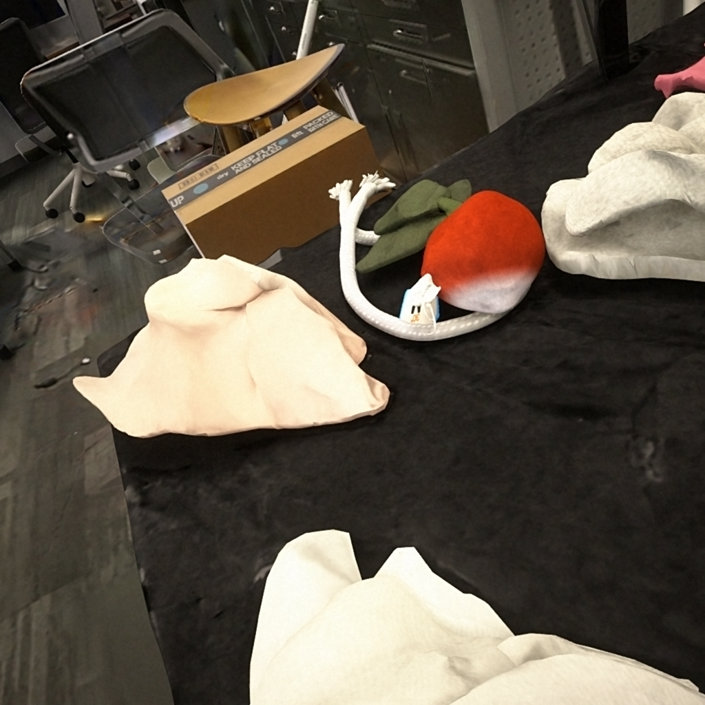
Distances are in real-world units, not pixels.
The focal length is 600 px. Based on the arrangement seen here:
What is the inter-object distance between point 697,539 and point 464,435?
132 mm

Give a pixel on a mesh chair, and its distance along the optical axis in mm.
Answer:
(179, 70), 1594 mm

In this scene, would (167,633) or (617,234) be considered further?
(617,234)

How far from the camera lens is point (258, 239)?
39.38 inches

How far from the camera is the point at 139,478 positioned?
441mm

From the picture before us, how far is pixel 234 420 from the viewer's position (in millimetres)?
397

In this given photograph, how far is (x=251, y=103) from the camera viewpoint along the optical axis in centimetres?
145.4

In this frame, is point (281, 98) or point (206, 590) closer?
point (206, 590)

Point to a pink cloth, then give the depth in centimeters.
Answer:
(679,82), 48.6 centimeters

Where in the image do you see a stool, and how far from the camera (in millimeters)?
[288, 85], 1431 millimeters

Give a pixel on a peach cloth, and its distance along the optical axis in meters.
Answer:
(246, 363), 0.403 meters

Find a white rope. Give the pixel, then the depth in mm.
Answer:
(384, 320), 451 mm

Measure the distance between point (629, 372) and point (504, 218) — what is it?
12.2 centimetres

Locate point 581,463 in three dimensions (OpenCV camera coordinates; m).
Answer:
(0.123, 0.060, 0.324)

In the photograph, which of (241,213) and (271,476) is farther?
(241,213)

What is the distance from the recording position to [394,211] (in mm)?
489

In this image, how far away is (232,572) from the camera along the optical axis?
35.3 centimetres

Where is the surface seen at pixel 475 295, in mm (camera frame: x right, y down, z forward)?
(81, -38, 398)

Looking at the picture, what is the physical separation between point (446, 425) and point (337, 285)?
203 millimetres

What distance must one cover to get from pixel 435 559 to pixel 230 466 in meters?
0.168

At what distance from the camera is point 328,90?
1.499 m

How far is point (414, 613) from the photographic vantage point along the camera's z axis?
0.932 feet
